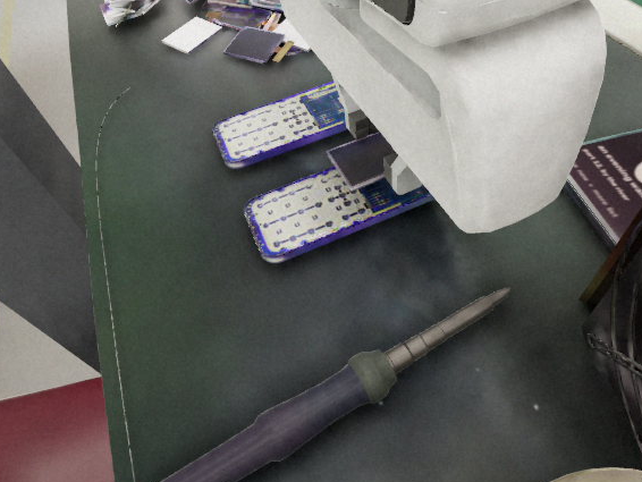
Prompt: Is pixel (516, 225) at less than 38 centimetres from the camera? (Y/N)
Response: Y

Prompt: Which object lies further away from the lens, pixel (624, 206) or the phone circuit board near (292, 117)?
Response: The phone circuit board near (292, 117)

Prompt: What's the depth to the soldering iron near (267, 447)? A rough figure will do. Write numbers in words.
Response: Nineteen centimetres

Prompt: Depth to pixel (436, 280), please. A rough figure will do. Write numbers in words.
Response: Twenty-five centimetres

